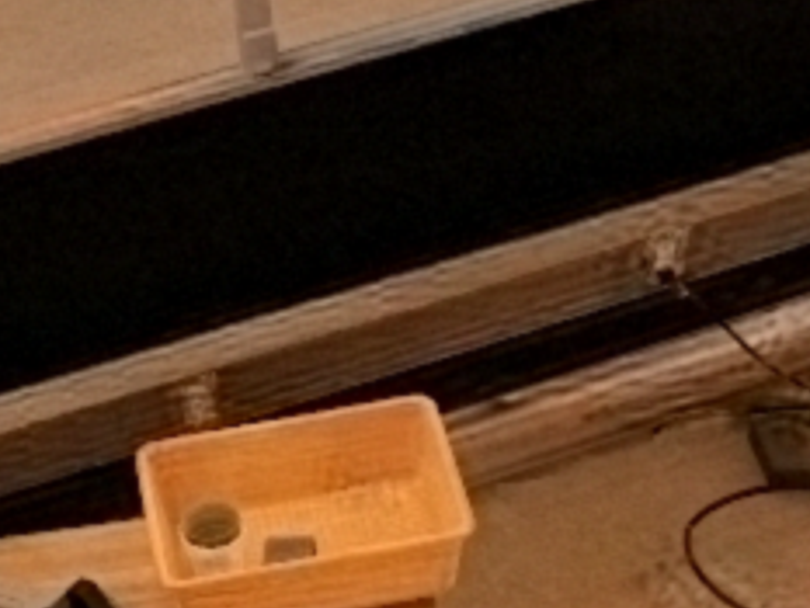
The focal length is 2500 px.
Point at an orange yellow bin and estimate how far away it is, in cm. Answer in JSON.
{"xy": [394, 550], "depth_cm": 315.5}
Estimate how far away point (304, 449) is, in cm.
339.8
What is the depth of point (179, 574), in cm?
331.9
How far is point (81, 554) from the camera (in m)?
3.388
